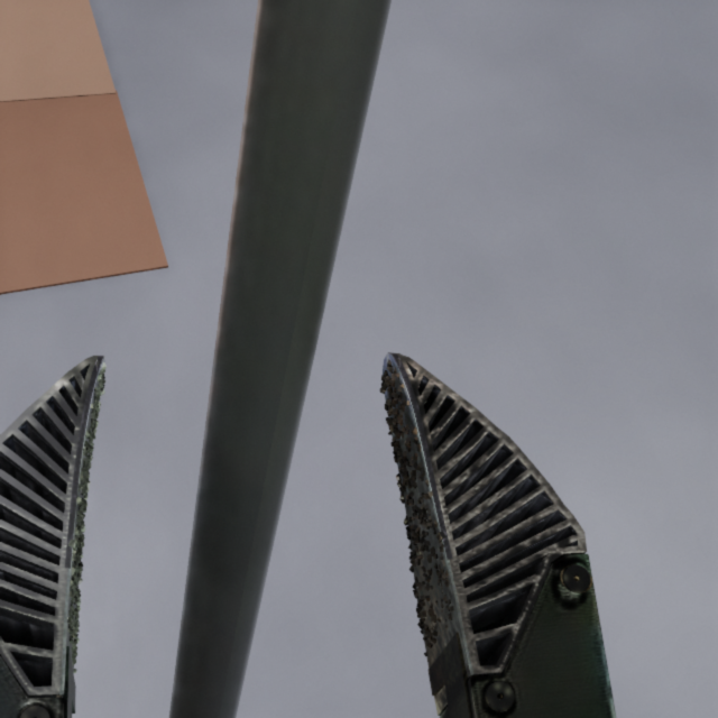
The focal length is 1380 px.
how far is it the spot at pixel (x=688, y=506) to the spot at pixel (x=408, y=586)
A) 2.8 feet B) 1.3 feet C) 0.3 feet D) 0.6 feet
Answer:
B
camera to the spot at pixel (x=155, y=265) distance pls
A) 10.7 feet B) 18.2 feet C) 6.3 feet
Answer:
C
Is the distance from the camera to the spot at pixel (x=699, y=360) greater than the distance to the spot at pixel (x=408, y=586)?
A) No B) Yes
Answer:
B
Work out how far the spot at pixel (x=423, y=407) is from the camera's viewpoint.
A) 0.6 feet B) 0.9 feet
Answer:
B
Taking depth into account, what's the distance between the spot at pixel (x=155, y=265) and the spot at pixel (x=699, y=360)?
A) 2.6 feet B) 24.2 feet C) 11.5 feet D) 5.4 feet
Answer:
A
